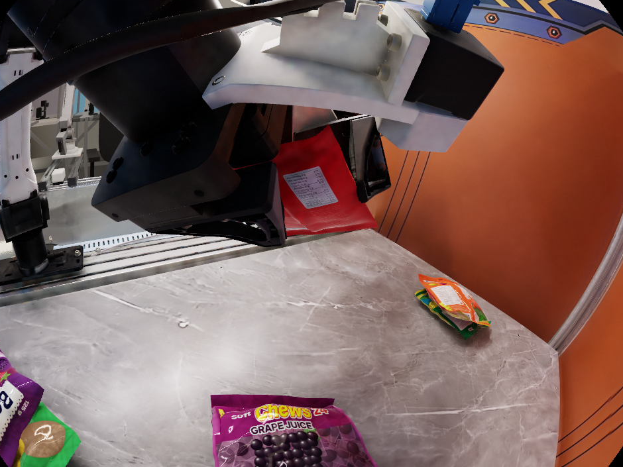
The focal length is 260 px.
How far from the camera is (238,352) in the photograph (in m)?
0.301

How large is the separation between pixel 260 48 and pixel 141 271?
440mm

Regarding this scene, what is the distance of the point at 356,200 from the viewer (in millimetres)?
161

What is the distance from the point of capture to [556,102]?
0.385 m

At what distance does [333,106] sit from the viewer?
0.230 ft

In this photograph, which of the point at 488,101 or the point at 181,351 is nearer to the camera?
the point at 181,351

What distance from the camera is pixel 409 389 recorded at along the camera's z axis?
0.983ft

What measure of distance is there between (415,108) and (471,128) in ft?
2.321

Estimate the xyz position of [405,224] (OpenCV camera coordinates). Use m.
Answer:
(0.302, -0.030, 0.793)

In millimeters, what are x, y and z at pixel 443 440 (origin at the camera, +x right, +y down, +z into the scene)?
(170, 262, 226)

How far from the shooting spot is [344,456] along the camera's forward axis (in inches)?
6.18

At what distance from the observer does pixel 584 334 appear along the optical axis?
351 mm

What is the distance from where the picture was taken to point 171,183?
60 millimetres

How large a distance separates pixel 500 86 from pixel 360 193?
0.700 metres

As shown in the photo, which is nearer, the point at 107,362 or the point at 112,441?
the point at 112,441

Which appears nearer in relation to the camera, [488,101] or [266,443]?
[266,443]

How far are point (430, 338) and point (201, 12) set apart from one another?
1.631 ft
